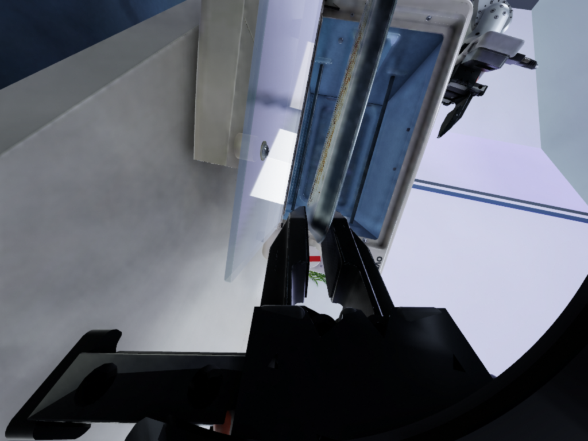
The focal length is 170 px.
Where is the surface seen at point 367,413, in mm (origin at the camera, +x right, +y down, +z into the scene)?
(9, 23, 21)

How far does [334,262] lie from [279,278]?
22mm

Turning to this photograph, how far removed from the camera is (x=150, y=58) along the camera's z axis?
6.2cm

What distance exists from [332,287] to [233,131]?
0.084 meters

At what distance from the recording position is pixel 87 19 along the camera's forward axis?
56.2 centimetres

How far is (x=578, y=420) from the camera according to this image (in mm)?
9

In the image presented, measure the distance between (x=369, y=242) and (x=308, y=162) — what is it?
0.235 meters

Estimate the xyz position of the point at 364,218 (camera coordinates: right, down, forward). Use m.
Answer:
(0.124, -0.004, 0.298)

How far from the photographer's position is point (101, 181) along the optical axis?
56mm

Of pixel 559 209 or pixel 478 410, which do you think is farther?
pixel 559 209

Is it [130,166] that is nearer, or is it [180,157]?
[130,166]

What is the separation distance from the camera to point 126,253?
69 millimetres

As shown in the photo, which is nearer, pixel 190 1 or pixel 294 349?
pixel 294 349

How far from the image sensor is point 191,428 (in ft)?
0.036

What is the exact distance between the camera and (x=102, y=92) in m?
0.051

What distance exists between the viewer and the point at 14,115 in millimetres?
44

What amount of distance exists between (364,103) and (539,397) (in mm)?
81
